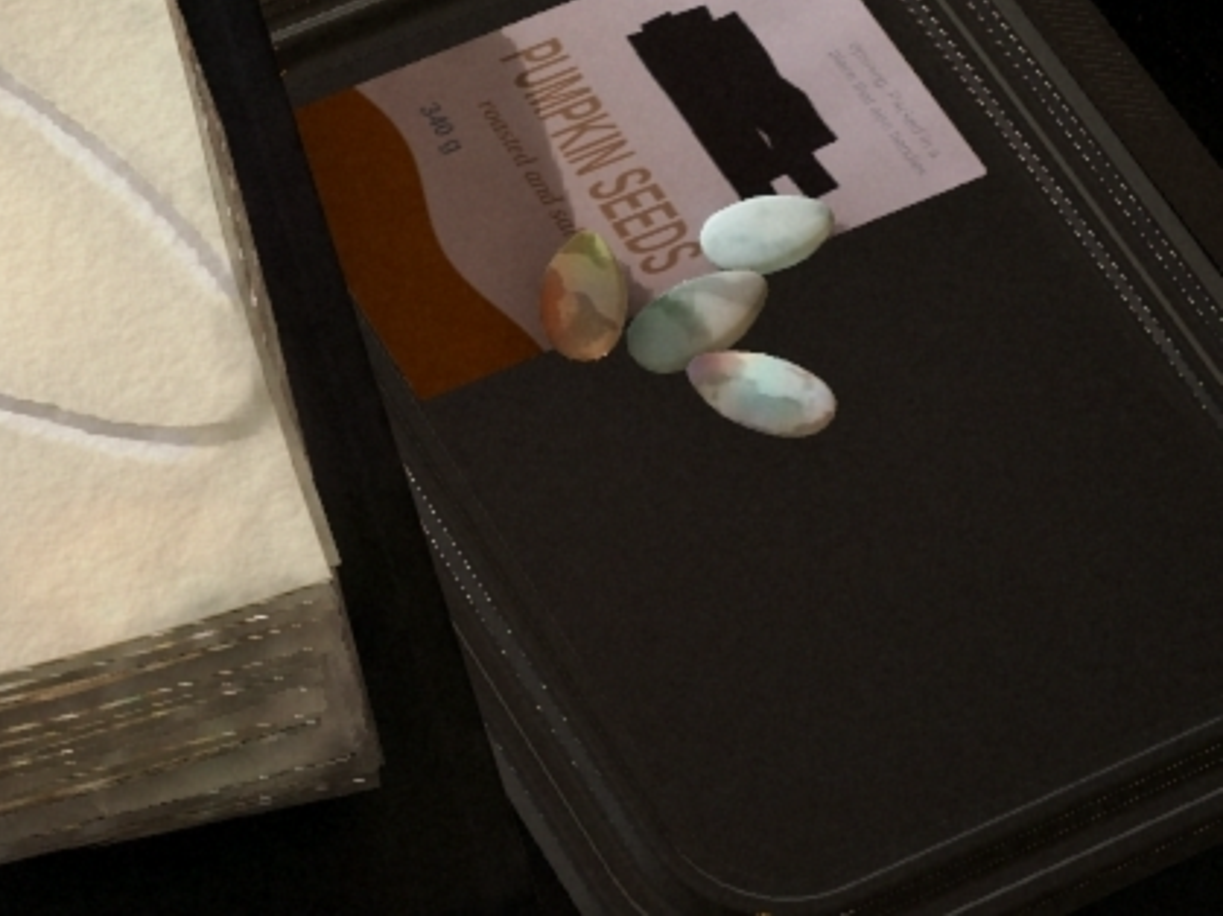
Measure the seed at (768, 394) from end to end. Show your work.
Real size ≈ 2.1 cm
Edges: (686, 367), (834, 417)
Size in the image = √((834 - 686)² + (417 - 367)²) = 156 px
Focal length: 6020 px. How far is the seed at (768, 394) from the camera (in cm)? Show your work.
Depth = focal length × real size / size in the image = 6020 × 2.1 / 156 = 81.0 cm
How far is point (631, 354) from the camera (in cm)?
81.5
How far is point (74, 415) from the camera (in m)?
0.709
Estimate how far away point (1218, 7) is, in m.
0.864
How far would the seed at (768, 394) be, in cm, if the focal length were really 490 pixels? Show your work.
Depth = focal length × real size / size in the image = 490 × 2.1 / 156 = 6.6 cm
